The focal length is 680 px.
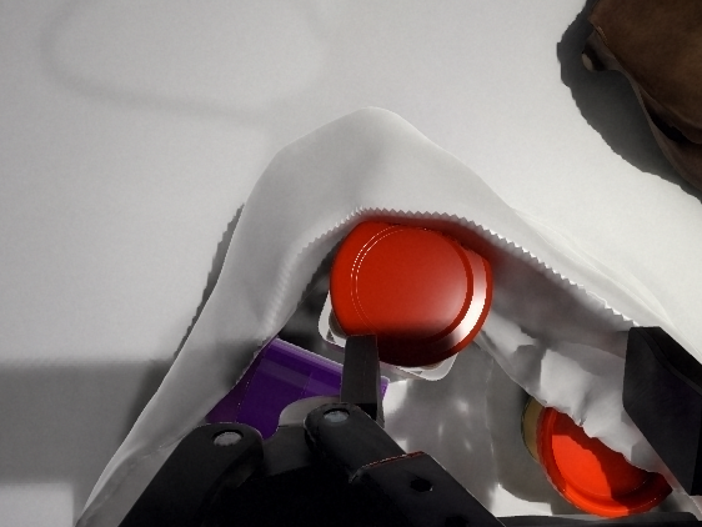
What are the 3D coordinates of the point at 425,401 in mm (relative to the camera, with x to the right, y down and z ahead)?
(30, 57, 276)

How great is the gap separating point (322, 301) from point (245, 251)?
76mm

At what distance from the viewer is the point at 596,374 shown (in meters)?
0.199

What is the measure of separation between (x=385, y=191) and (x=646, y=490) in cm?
14.2

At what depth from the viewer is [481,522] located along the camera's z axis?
0.083 meters

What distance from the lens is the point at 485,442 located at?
10.72 inches

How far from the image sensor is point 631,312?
6.52 inches

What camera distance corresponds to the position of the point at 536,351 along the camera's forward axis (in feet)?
0.677

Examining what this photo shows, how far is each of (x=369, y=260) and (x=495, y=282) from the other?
0.037m

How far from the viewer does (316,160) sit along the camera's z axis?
197 millimetres

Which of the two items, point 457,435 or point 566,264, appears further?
point 457,435

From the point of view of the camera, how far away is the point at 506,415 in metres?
0.277

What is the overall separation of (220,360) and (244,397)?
3.3 centimetres

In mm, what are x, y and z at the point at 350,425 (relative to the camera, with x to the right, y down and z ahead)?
(0, 27, 115)

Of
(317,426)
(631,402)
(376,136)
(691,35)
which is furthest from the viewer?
(691,35)

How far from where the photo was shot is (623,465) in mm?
229

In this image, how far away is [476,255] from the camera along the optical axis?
18.1 centimetres

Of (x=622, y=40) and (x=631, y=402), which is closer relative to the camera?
(x=631, y=402)

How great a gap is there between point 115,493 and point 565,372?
0.455ft

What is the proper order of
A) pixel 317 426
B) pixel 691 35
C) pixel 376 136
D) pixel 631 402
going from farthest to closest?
pixel 691 35
pixel 376 136
pixel 631 402
pixel 317 426

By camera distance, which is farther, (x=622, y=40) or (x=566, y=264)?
(x=622, y=40)

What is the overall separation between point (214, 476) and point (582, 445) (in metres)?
0.165

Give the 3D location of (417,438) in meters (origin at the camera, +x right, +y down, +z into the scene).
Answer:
(0.027, 0.071, 0.273)
